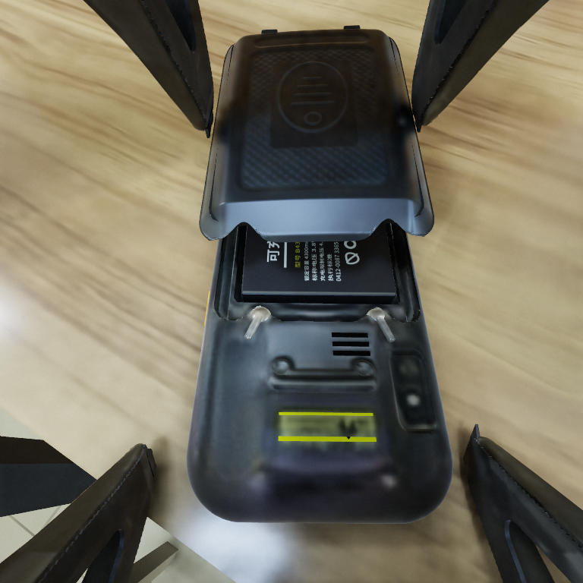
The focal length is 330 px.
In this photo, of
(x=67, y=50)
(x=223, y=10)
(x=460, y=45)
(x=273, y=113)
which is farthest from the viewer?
(x=223, y=10)

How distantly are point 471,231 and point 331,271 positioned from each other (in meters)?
0.078

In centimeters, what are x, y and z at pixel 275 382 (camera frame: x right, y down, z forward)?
(-0.4, 2.3, 8.4)

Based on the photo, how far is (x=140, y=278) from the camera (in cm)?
13.3

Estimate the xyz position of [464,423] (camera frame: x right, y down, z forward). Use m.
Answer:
(0.057, 0.044, 0.109)

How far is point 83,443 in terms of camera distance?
105 millimetres

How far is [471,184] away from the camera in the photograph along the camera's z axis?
0.521 feet

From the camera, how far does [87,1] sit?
61 millimetres

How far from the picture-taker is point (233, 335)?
9.6 centimetres

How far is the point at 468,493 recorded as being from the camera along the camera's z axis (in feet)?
0.329

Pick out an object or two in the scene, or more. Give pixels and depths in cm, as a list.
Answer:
- black handheld scanner (274, 408): 8.1 cm
- black battery cover (339, 105): 9.7 cm

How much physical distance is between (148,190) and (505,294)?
0.528 feet

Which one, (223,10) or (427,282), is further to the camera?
(223,10)

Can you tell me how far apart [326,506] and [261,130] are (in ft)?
0.325

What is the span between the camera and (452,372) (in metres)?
0.117

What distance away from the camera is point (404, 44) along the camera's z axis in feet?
0.705

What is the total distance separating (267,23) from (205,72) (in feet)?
0.581

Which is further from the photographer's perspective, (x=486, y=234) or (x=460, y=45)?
(x=486, y=234)
